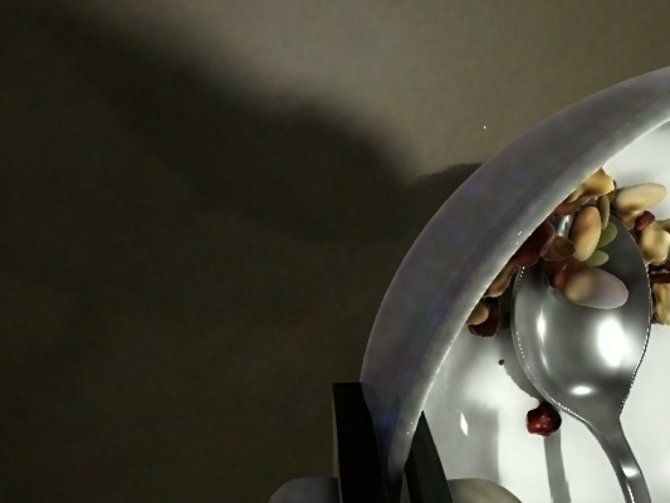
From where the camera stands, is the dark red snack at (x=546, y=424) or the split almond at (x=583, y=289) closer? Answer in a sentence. Out of the dark red snack at (x=546, y=424) and the split almond at (x=583, y=289), closest to the camera is the split almond.
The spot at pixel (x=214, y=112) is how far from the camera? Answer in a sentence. The spot at pixel (x=214, y=112) lies at roughly 17.3 cm from the camera.
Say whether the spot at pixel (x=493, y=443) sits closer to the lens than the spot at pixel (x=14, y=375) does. yes
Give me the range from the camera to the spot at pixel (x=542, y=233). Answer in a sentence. The distance between the lens and the spot at pixel (x=542, y=233) is 10.4 cm.
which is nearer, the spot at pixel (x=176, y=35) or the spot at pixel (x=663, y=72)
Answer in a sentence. In the depth comparison of the spot at pixel (x=176, y=35) and the spot at pixel (x=663, y=72), the closer one is the spot at pixel (x=663, y=72).
